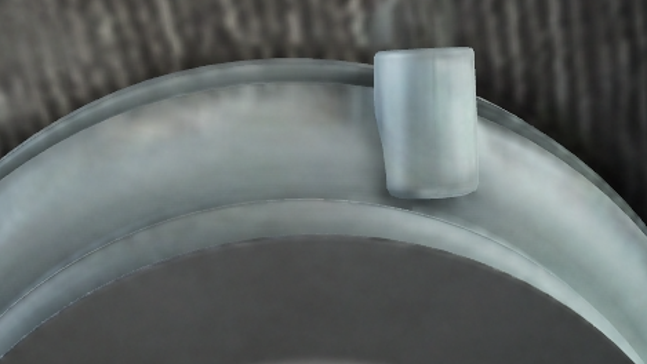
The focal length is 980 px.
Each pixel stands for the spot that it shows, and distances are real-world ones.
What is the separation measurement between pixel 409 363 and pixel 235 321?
20mm

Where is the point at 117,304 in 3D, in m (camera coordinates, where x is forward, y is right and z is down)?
(0.102, -0.022, 0.013)

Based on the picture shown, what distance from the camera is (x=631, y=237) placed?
0.141 m

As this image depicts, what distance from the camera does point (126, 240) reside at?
120mm

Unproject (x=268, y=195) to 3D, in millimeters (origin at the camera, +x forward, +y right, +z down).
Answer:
(128, -7, 2)

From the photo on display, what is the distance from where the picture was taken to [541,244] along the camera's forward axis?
0.440ft

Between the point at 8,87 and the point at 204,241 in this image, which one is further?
the point at 8,87

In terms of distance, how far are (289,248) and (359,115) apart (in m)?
0.034

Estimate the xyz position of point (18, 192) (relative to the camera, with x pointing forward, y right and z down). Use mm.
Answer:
(131, -42, 1)

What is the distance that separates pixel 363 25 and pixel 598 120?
0.128 ft

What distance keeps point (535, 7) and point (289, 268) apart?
0.066 meters

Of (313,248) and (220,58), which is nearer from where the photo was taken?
(313,248)

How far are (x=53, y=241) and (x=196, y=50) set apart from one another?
0.036m

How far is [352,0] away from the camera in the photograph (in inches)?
5.70

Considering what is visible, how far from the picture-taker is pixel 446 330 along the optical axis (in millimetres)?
106

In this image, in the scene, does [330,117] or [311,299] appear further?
[330,117]

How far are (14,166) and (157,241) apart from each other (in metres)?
0.033

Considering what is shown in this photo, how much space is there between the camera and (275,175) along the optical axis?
128 mm

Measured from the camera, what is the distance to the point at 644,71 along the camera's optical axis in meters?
0.151

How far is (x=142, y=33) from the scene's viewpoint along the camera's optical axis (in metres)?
0.142

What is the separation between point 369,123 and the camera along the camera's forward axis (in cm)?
13.1
